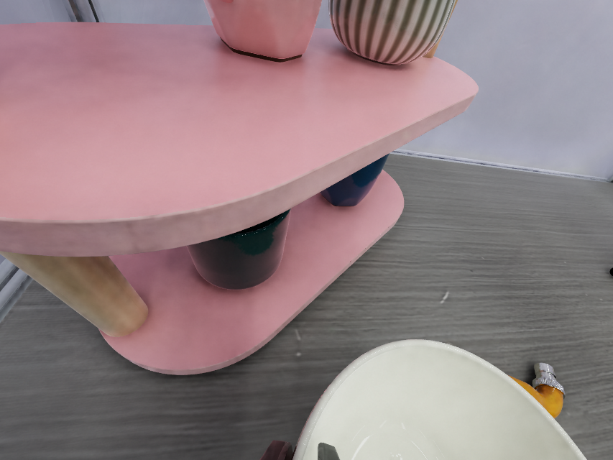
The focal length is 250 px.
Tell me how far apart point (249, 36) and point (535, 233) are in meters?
0.522

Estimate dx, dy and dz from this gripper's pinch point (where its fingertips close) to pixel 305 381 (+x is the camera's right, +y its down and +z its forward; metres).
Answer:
(0.001, 0.057, 0.126)

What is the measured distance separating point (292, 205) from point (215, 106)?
61 millimetres

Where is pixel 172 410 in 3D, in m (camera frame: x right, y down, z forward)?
(-0.101, 0.138, 0.197)

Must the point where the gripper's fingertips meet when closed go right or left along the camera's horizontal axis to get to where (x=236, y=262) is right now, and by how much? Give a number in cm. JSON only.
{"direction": "left", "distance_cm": 5.1}

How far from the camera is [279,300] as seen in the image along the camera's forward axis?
0.234 m

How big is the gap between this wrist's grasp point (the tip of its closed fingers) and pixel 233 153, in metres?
0.109

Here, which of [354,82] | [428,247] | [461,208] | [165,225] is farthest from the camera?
[461,208]

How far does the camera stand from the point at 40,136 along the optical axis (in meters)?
0.085

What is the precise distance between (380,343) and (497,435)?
14.1cm

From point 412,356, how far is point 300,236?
191 millimetres

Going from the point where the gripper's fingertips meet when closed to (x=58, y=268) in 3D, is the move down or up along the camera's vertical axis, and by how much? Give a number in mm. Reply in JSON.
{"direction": "up", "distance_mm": 58}

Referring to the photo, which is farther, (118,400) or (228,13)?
(118,400)

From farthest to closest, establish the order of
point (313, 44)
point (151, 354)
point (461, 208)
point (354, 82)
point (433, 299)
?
point (461, 208) > point (433, 299) > point (313, 44) > point (151, 354) > point (354, 82)

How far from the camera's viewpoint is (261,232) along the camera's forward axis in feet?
0.575

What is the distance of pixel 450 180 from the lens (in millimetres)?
475

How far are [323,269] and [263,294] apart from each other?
0.068 meters

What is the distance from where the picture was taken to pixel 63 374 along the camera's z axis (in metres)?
0.206

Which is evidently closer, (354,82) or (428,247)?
(354,82)

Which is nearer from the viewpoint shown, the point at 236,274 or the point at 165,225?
the point at 165,225

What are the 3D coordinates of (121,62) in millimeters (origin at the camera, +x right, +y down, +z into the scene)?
(-90, -83, 130)

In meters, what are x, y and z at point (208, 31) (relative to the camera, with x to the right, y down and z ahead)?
(-0.071, -0.147, 0.189)

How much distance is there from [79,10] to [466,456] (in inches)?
23.76

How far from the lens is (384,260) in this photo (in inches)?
12.56

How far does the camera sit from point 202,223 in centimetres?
7.8

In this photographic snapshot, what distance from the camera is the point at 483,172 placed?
0.518 metres

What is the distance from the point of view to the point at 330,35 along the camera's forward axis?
0.841 ft
